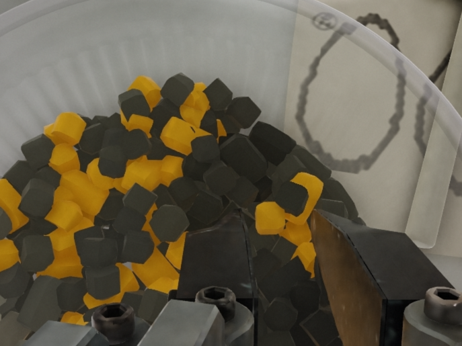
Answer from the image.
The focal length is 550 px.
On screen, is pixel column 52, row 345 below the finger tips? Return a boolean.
True.

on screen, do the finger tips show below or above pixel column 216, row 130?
Below.

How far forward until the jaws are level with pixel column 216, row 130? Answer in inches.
1.0 in.

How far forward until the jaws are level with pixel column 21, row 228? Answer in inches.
0.4 in.

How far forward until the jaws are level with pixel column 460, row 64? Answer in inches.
1.9 in.

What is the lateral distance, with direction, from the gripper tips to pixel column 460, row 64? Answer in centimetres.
Right 6.4 cm.

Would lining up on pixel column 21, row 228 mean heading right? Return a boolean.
False

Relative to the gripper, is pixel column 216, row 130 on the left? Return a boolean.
True

